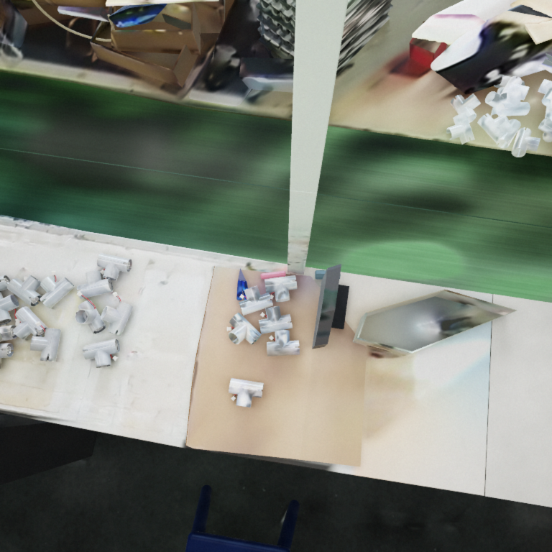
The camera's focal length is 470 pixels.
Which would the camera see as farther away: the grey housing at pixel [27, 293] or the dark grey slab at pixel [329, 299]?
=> grey housing
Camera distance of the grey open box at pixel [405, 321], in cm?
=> 108.7
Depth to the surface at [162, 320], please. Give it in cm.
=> 109.4
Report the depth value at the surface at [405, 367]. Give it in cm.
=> 106.6
